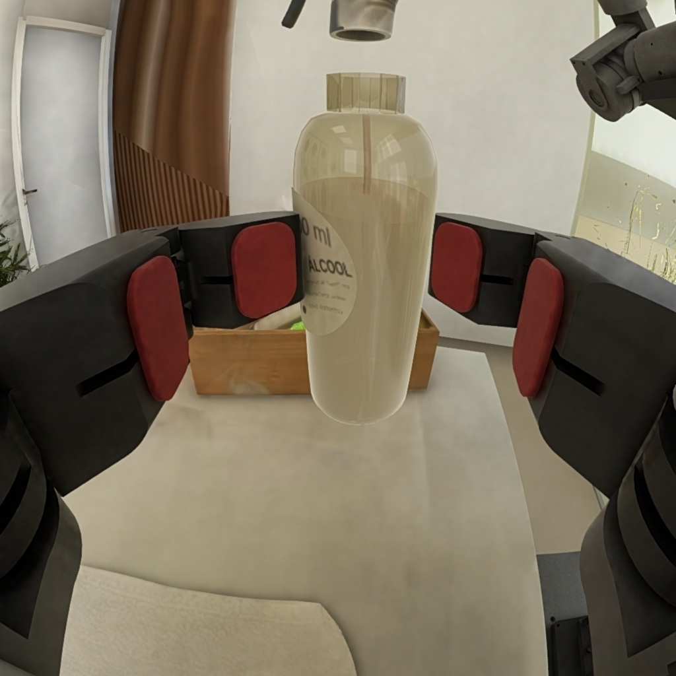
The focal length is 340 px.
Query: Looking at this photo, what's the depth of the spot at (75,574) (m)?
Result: 0.037 metres.
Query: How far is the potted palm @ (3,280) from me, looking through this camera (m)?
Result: 1.066 metres.
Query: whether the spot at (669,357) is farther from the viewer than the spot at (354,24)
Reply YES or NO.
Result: NO.
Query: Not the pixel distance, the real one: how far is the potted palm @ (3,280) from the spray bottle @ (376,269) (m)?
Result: 1.875 metres.
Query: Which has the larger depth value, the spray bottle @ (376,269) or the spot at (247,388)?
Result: The spot at (247,388).
